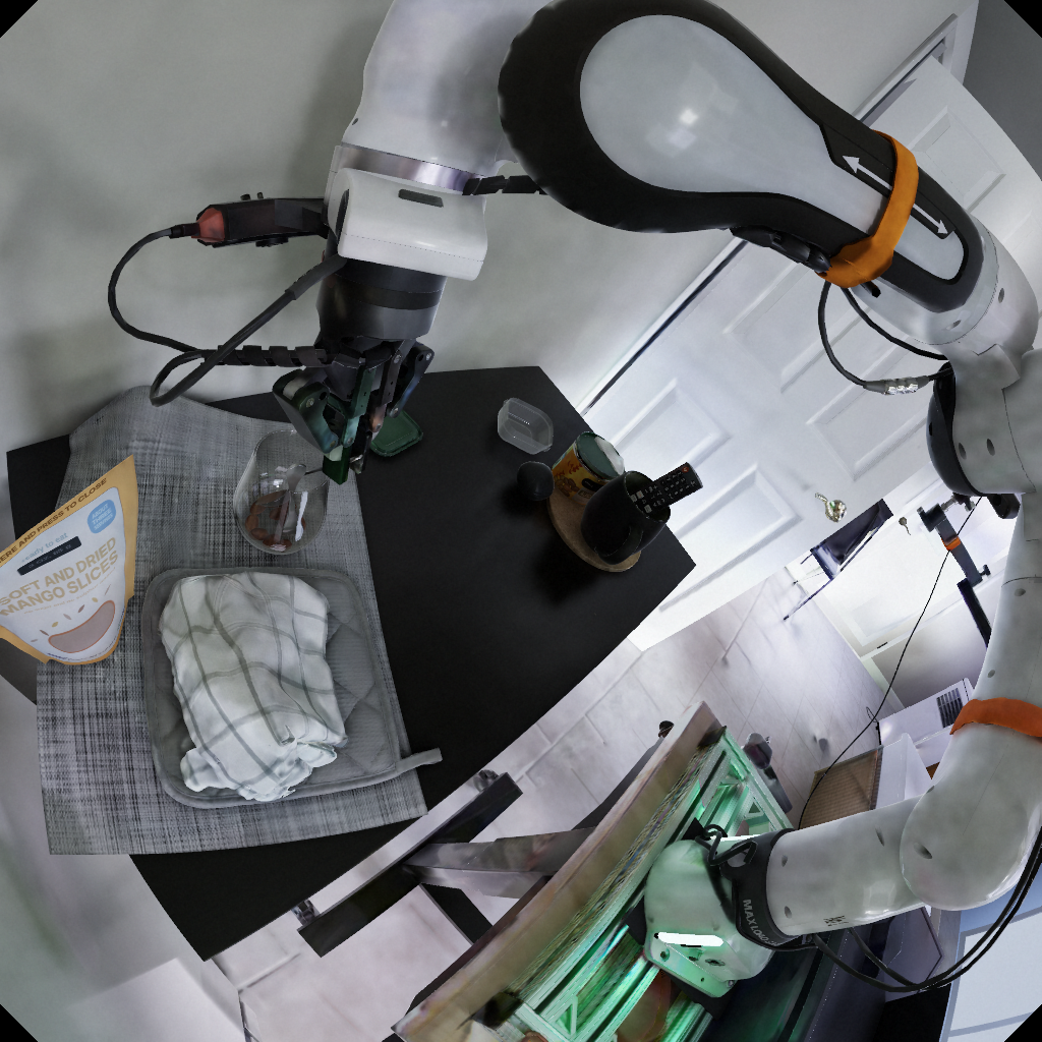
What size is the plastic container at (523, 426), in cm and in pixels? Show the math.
Actual span ≈ 9.4 cm
Edges: (498, 413), (552, 440)
Span in pixels = √((552 - 498)² + (440 - 413)²) = 60 px
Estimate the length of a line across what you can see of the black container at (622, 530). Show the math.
Actual span ≈ 10.3 cm
Edges: (602, 486), (643, 548)
Span in pixels = √((643 - 602)² + (548 - 486)²) = 74 px
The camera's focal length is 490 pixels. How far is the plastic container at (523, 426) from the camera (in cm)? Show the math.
Depth = focal length × actual span / span in pixels = 490 × 9.4 / 60 = 76.8 cm
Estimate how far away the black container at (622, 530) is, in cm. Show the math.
Depth = focal length × actual span / span in pixels = 490 × 10.3 / 74 = 68.2 cm
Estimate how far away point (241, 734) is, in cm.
26.7
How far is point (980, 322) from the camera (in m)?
0.199
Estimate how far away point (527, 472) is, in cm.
66.6
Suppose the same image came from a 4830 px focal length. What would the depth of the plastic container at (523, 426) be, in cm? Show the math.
Depth = focal length × actual span / span in pixels = 4830 × 9.4 / 60 = 756.7 cm
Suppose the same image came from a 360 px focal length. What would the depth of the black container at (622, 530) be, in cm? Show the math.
Depth = focal length × actual span / span in pixels = 360 × 10.3 / 74 = 50.1 cm
